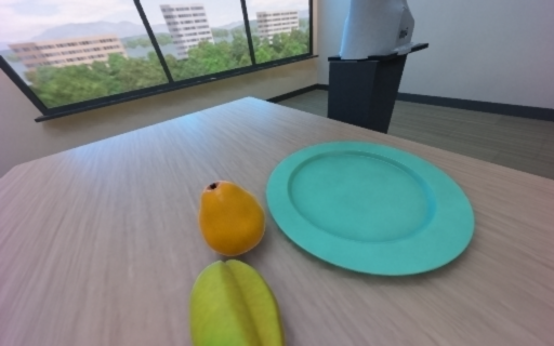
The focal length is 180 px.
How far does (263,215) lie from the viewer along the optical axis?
0.196 metres

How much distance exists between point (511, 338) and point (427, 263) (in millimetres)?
58

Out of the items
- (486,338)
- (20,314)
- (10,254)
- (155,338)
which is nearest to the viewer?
(486,338)

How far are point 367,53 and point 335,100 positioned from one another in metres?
0.138

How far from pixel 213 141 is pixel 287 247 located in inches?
14.03

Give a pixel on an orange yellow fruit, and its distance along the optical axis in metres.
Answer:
[224, 221], 0.168 metres

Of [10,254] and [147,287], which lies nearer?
[147,287]

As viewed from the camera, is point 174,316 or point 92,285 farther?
point 92,285

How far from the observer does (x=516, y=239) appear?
0.582ft

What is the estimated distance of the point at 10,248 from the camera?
0.835 feet

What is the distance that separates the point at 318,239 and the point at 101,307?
0.745ft

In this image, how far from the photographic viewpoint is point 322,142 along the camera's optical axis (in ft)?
1.263

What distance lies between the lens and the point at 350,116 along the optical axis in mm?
529

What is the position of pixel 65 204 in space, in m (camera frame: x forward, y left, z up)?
(0.321, 0.381, -0.058)

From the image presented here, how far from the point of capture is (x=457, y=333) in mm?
131

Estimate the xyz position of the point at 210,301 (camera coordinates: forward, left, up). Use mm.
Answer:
(116, 43, -83)

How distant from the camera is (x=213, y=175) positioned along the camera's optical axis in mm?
336

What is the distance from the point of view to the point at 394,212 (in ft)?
0.704

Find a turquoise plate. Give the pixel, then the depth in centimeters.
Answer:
[338, 224], 21.1 centimeters
